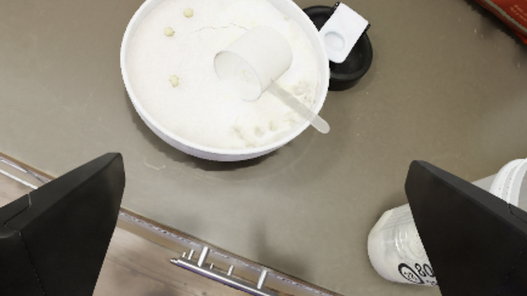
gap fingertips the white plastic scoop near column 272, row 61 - 18.4 centimeters.
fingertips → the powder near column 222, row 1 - 25.2 centimeters.
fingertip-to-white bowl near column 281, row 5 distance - 25.6 centimeters.
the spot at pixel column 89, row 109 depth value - 31.8 centimeters.
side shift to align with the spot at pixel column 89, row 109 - Left: 14.3 centimeters.
